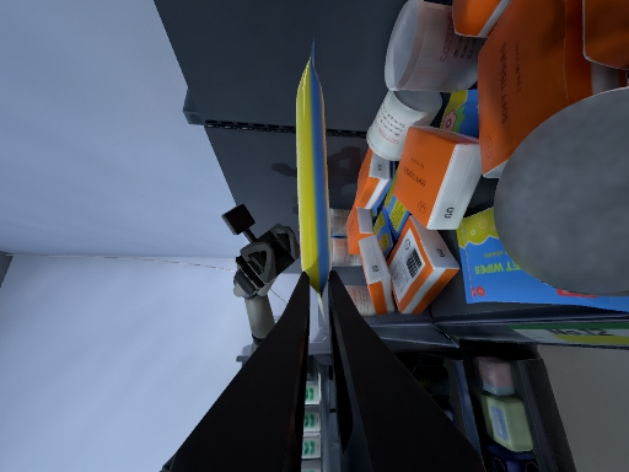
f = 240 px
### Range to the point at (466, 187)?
23.1 cm.

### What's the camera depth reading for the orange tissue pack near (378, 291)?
37.8 cm.

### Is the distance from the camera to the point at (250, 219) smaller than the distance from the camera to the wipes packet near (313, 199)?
No.

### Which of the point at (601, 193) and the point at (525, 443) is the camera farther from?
The point at (525, 443).

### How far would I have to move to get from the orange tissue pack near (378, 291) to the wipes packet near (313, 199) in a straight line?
30.8 cm.

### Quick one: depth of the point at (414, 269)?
30.3 cm.

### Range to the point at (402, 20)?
24.5 cm.

